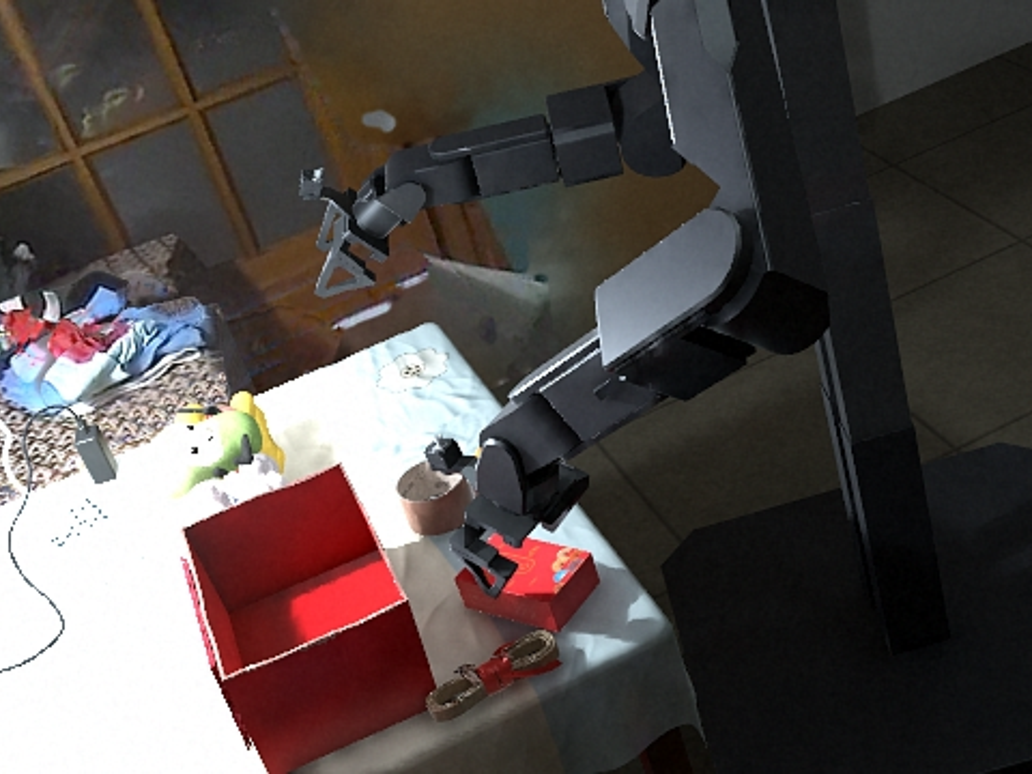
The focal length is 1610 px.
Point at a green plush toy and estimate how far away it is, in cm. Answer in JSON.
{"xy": [203, 446], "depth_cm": 180.3}
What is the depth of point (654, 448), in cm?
304.3
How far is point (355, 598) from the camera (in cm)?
168.2
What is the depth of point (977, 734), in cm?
196.9
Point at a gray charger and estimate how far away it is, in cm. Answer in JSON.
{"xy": [102, 459], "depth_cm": 191.7}
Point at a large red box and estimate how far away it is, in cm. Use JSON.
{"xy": [289, 628], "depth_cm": 166.7}
